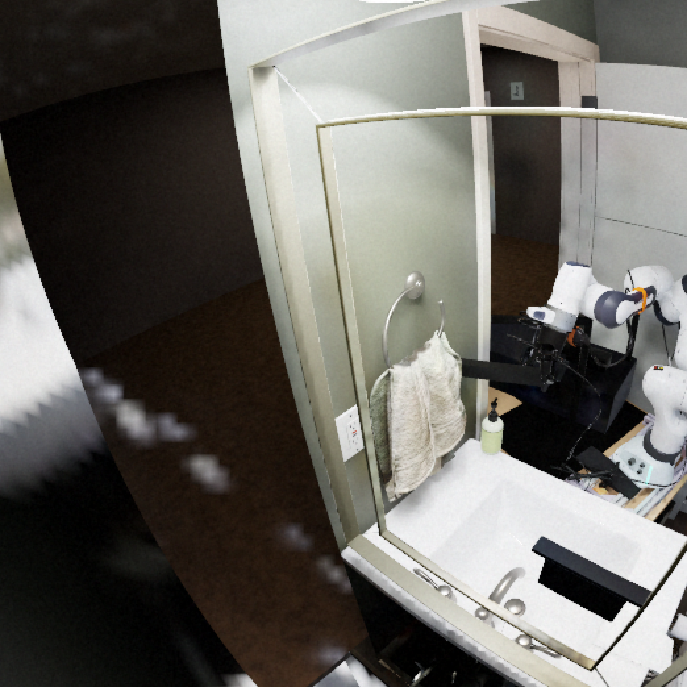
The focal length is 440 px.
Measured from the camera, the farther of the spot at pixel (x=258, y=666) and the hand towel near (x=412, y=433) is the spot at pixel (x=258, y=666).
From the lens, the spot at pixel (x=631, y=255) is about 1.4 metres away.
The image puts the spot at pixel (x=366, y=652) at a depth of 1.5 metres.
